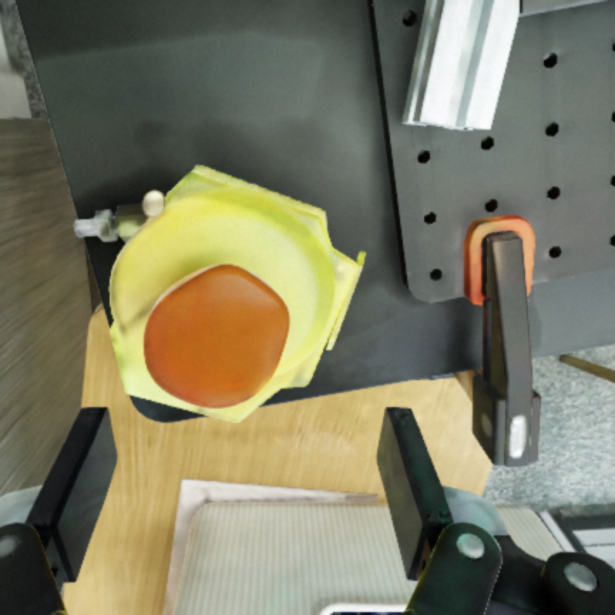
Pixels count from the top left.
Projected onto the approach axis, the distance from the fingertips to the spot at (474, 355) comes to 8.7 centimeters.
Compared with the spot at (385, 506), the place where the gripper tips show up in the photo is higher.
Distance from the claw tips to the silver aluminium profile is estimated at 14.6 centimeters.
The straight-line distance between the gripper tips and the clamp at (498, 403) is 11.8 centimeters.
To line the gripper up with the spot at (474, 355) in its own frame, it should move 10.7 centimeters to the right and 4.5 centimeters down.
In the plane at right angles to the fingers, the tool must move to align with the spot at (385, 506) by 9.7 centimeters to the right and 23.0 centimeters down.
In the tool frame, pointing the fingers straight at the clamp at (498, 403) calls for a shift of 10.2 centimeters to the right and 3.9 centimeters down.
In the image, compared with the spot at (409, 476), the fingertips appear higher.
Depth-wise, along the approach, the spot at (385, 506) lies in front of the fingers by 14.4 centimeters.
